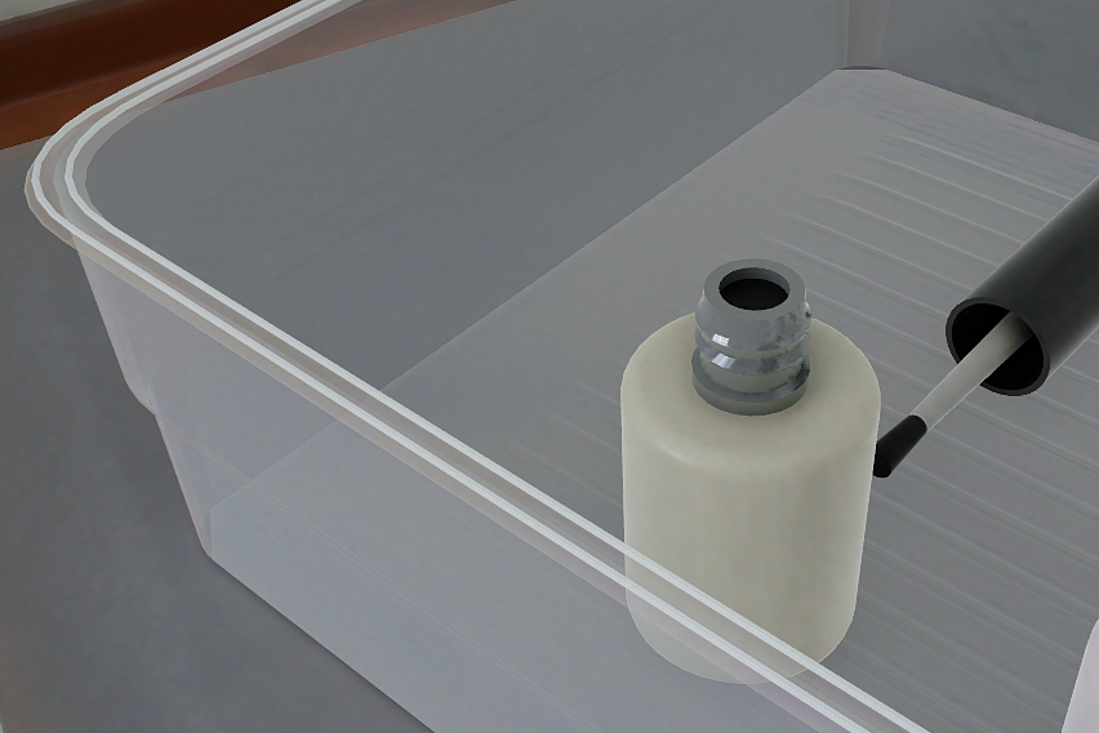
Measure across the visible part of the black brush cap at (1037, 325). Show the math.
Actual size ≈ 1.6 cm
Edge pixels: (988, 276), (1069, 357)
Apparent size = √((1069 - 988)² + (357 - 276)²) = 115 px
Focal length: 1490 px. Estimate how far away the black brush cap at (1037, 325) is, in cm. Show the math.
Distance = focal length · actual size / apparent size = 1490 · 1.6 / 115 = 20.7 cm
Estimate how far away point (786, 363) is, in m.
0.16
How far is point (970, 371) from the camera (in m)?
0.21
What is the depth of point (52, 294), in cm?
25.7
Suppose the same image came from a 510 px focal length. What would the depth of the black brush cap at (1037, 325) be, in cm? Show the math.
Distance = focal length · actual size / apparent size = 510 · 1.6 / 115 = 7.1 cm
